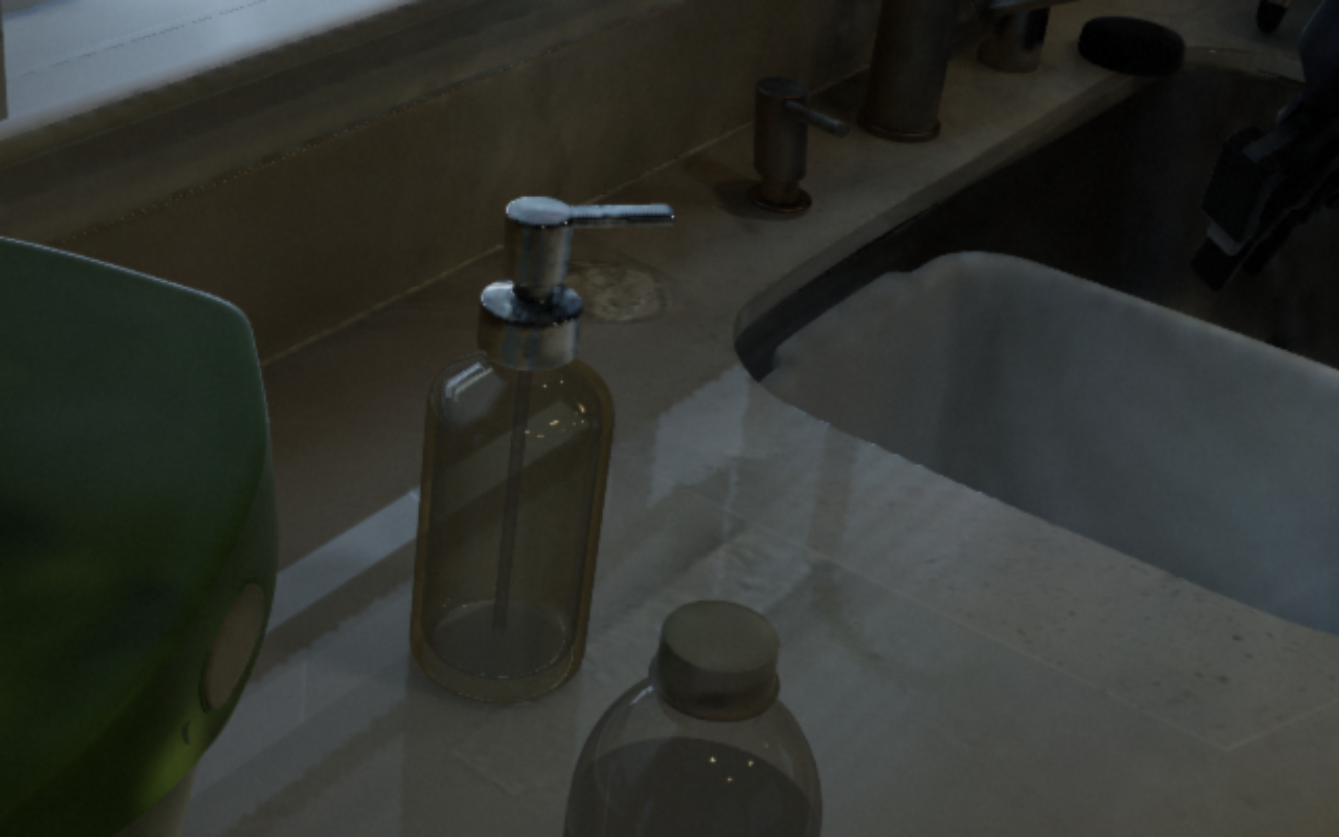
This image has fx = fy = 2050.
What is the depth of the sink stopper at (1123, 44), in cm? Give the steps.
Physical size ≈ 7.4 cm
Edge pixels: (1079, 36), (1184, 56)
Size in pixels = √((1184 − 1079)² + (56 − 36)²) = 107 px
Distance = focal length × physical size ÷ size in pixels = 2050 × 7.4 ÷ 107 = 141.8 cm
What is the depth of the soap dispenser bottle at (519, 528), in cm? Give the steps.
Physical size ≈ 6.7 cm
Edge pixels: (418, 518), (600, 537)
Size in pixels = √((600 − 418)² + (537 − 518)²) = 183 px
Distance = focal length × physical size ÷ size in pixels = 2050 × 6.7 ÷ 183 = 75.1 cm
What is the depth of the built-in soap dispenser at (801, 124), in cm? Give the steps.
Physical size ≈ 5.4 cm
Edge pixels: (801, 82), (801, 177)
Size in pixels = 177 − 82 = 95 px
Distance = focal length × physical size ÷ size in pixels = 2050 × 5.4 ÷ 95 = 116.5 cm
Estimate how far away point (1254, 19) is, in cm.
157.2
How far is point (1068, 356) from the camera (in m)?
1.243
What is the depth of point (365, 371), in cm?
96.9
